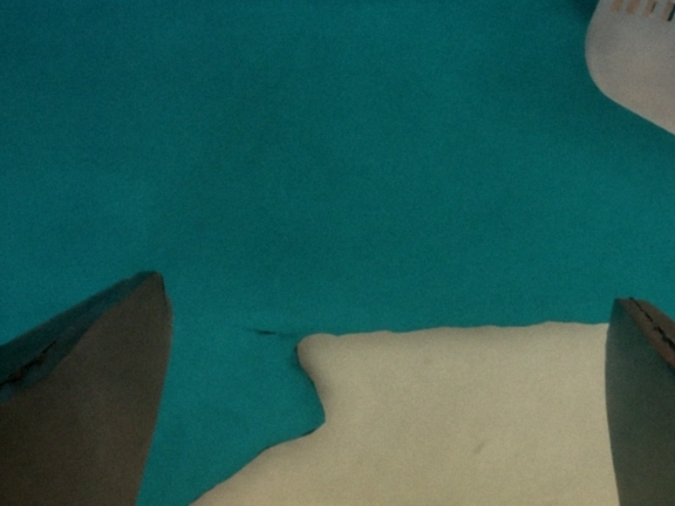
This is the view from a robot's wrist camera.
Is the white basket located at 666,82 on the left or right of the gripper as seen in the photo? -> right
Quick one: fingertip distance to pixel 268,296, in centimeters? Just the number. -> 24.3
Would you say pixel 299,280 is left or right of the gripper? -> left
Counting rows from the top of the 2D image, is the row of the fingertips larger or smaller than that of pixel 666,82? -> larger
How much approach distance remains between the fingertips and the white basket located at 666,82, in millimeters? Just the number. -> 127
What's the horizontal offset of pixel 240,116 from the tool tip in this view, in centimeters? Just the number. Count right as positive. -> -6.5
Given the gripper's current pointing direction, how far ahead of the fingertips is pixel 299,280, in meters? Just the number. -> 0.140
